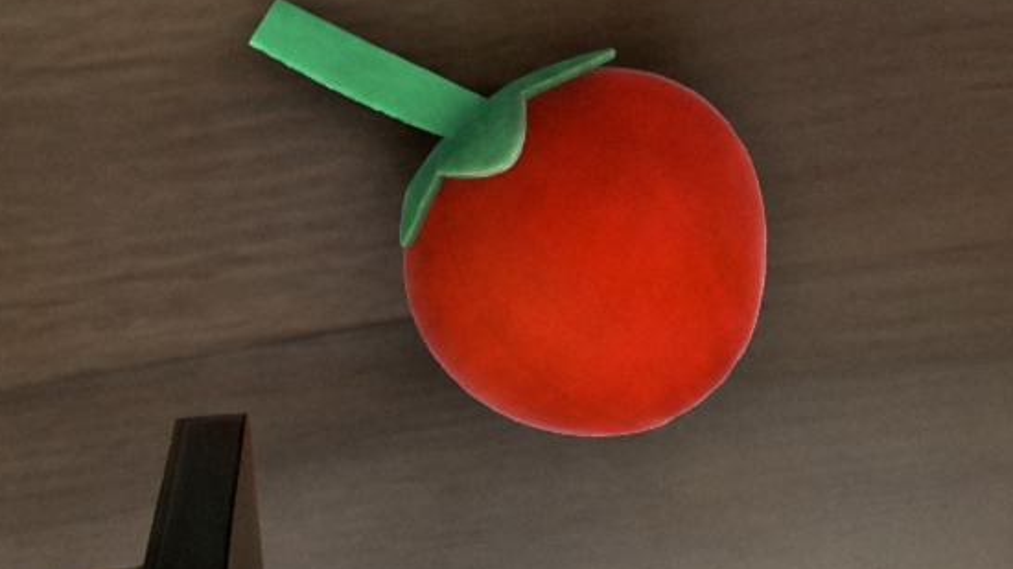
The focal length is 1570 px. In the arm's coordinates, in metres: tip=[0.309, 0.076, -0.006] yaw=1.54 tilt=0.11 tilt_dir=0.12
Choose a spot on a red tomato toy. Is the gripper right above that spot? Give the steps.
Red tomato toy: pixel (584, 236)
Spot straight below the gripper: (578, 266)
Gap right in the image ≈ 0.001 m
Gap up in the image ≈ 0.003 m
Image right, in the arm's axes = (cos(yaw), sin(yaw)) = (cos(1.54), sin(1.54)) = (0.031, 1.000)
Image up, in the arm's axes = (-sin(yaw), cos(yaw)) = (-1.000, 0.031)
Move = gap right * image right + gap up * image up = 0.001 * (0.031, 1.000) + 0.003 * (-1.000, 0.031) = (-0.003, 0.001) m
Target = tip + move = (0.309, 0.076) + (-0.003, 0.001) = (0.306, 0.077) m
Length of the move = sqrt((-0.003)^2 + 0.001^2) = 0.003 m
Lined up (within 0.02 m)? 0.003 < 0.02, so yes
